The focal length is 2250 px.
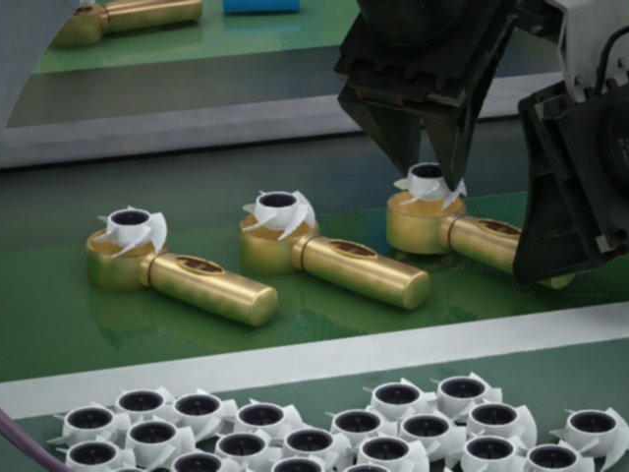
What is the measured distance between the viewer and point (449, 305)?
128.2 cm

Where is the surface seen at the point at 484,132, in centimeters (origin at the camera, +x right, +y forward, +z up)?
(11.5, 152.7, 7.0)

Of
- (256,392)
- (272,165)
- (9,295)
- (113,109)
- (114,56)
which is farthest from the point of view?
(114,56)

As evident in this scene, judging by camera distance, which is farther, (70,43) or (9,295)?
(70,43)

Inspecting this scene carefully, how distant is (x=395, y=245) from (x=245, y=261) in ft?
0.30

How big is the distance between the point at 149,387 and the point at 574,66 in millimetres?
284

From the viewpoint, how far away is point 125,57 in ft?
5.48

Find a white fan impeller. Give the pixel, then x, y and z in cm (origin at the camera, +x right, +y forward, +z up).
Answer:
[428, 175], at (6.8, 133.2, 3.6)

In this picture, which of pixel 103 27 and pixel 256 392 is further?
pixel 103 27

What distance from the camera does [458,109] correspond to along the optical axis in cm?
125.8

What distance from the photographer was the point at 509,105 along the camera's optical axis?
1.55 m

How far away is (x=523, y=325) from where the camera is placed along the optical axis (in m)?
1.24

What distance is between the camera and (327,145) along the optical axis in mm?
1506

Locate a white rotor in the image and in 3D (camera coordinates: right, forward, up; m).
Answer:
(608, 434), at (0.144, 1.100, -0.097)

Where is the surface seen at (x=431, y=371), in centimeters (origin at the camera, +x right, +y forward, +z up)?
(6.2, 119.5, -7.2)

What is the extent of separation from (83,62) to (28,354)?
0.47 m

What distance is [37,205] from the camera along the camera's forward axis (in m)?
1.42

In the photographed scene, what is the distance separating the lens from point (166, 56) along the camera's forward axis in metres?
1.67

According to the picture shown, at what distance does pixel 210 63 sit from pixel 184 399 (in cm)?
56.2
